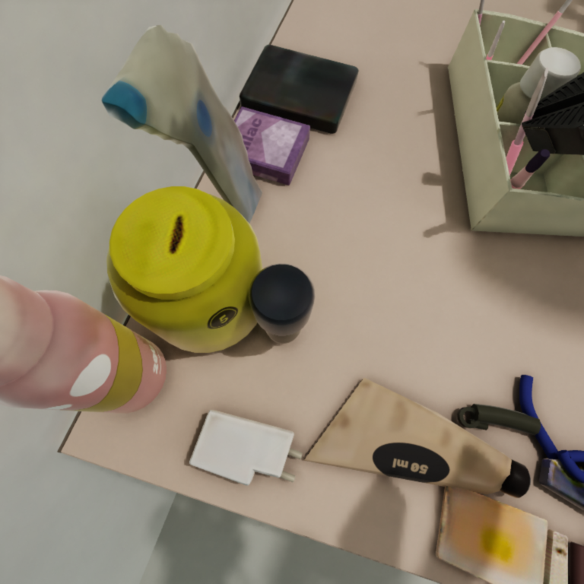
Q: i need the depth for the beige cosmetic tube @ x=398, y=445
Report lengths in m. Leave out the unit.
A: 0.257
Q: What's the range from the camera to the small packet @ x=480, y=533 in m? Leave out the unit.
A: 0.249
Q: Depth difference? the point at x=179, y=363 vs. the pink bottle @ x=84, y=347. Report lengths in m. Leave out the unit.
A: 0.120
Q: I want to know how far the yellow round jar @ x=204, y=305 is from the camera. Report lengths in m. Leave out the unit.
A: 0.213
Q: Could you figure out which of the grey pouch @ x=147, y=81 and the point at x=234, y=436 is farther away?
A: point at x=234, y=436
